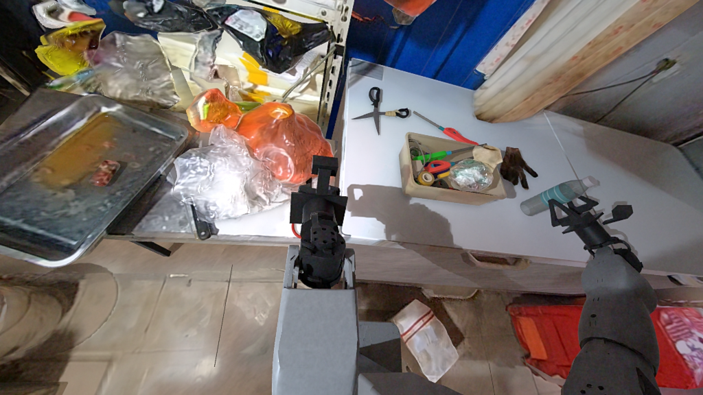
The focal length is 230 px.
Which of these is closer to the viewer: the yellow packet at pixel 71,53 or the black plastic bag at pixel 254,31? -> black plastic bag
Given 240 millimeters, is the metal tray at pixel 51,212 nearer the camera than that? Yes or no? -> No.
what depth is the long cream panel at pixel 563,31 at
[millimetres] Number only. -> 657
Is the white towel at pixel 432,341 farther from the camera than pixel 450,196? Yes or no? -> Yes.
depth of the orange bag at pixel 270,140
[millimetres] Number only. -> 591
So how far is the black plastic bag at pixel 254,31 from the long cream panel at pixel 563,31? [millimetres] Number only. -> 873
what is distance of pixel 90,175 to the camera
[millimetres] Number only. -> 560
